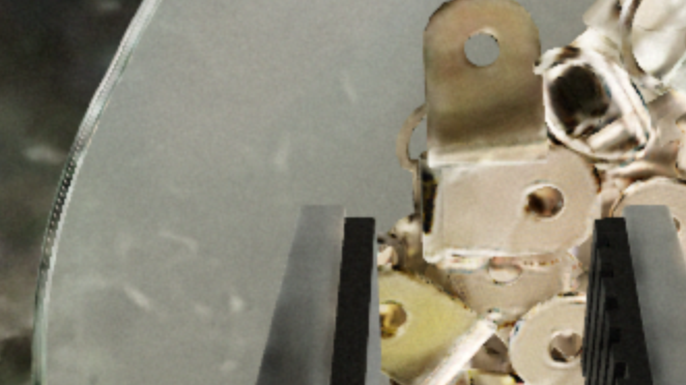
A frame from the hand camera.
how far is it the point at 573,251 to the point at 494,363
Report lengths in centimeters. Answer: around 1.9 centimeters
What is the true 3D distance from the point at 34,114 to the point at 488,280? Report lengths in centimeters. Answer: around 6.3 centimeters
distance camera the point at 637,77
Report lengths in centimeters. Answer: around 15.3 centimeters
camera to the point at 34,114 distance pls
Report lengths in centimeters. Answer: around 17.5 centimeters
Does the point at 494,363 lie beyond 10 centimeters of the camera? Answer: yes
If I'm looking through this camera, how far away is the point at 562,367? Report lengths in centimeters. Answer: around 16.6 centimeters
